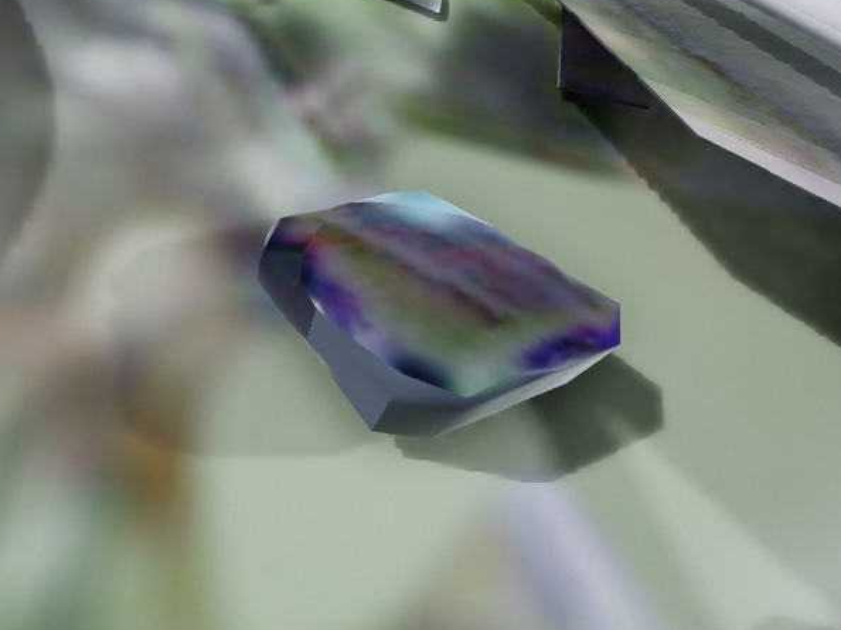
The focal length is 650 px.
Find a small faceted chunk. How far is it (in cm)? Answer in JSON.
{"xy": [405, 337], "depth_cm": 6.5}
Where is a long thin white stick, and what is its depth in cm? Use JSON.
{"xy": [814, 7], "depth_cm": 9.4}
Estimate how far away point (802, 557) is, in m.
0.087
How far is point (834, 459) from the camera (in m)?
0.099
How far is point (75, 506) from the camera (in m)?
0.060
